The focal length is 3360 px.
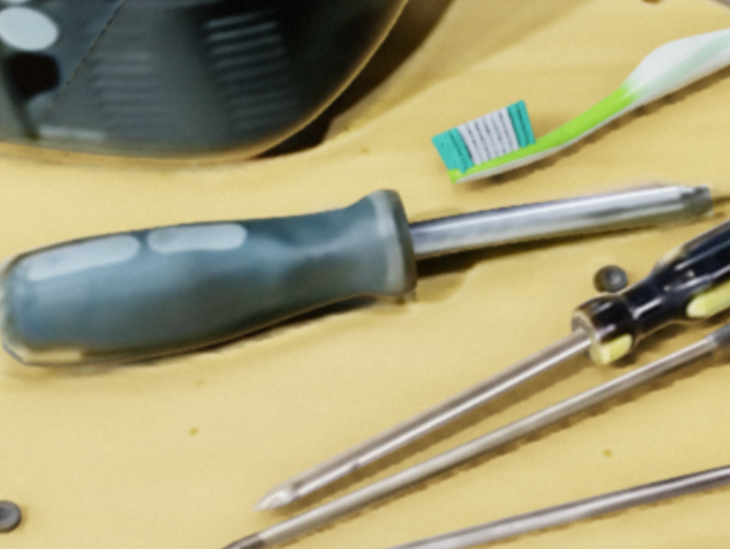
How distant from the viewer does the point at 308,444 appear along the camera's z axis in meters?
0.845

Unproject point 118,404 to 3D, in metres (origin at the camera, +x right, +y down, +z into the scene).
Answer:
(-0.062, 0.033, 0.857)

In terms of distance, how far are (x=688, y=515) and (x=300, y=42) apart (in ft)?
0.544

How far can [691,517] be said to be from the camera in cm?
82.3

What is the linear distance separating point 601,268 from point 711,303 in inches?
1.39

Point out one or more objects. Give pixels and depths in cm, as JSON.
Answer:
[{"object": "large screwdriver", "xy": [152, 300], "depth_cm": 84.9}]

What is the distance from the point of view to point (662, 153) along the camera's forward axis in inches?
35.86

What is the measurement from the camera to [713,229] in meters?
0.865

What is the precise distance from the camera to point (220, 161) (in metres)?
0.915

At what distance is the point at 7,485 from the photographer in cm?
84.1

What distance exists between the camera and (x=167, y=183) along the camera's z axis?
2.990 feet

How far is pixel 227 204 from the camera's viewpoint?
90.5 centimetres

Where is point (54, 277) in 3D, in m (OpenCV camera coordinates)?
(-0.078, 0.001, 0.848)

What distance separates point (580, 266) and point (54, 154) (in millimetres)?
150

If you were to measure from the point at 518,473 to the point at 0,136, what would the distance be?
177 mm
